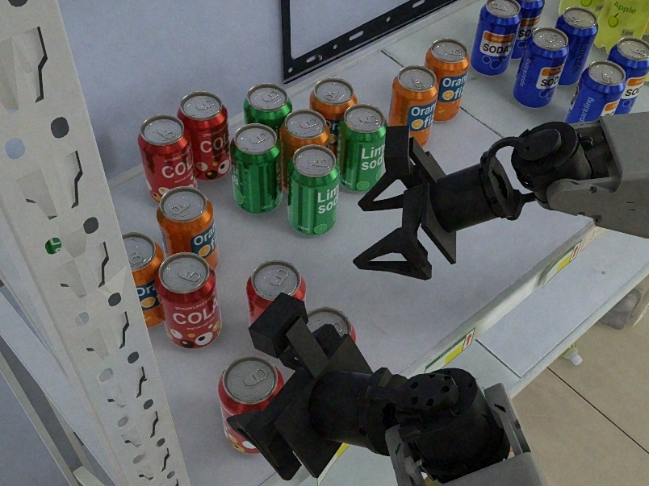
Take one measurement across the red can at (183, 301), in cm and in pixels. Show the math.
Real span ≈ 6.4 cm
Endpoints: (160, 307), (217, 293)
Span in the image = √((217 - 160)² + (307 - 293)²) = 59 px
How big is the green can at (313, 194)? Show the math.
Real span ≈ 12.0 cm
Endpoints: (313, 144), (313, 235)
Span in the image = 235 - 144 = 91 px
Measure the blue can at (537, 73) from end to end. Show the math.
Real span ≈ 12.2 cm
Endpoints: (527, 107), (553, 28)
Span in the image = √((553 - 527)² + (107 - 28)²) = 83 px
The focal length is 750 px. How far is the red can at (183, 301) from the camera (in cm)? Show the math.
Distance = focal length · real span / span in the image = 750 · 6.4 / 59 = 81.4 cm
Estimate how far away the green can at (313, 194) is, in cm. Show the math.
Distance = focal length · real span / span in the image = 750 · 12.0 / 91 = 98.9 cm
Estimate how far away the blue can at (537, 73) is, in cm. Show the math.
Distance = focal length · real span / span in the image = 750 · 12.2 / 83 = 110.2 cm
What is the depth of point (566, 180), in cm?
67.4
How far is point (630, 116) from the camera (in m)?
0.707
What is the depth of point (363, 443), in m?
0.566
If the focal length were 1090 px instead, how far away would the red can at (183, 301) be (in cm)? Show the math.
Distance = focal length · real span / span in the image = 1090 · 6.4 / 59 = 118.2 cm
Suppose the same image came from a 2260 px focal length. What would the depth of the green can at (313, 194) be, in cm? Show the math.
Distance = focal length · real span / span in the image = 2260 · 12.0 / 91 = 298.0 cm
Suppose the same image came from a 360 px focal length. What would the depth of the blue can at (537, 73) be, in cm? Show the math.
Distance = focal length · real span / span in the image = 360 · 12.2 / 83 = 52.9 cm
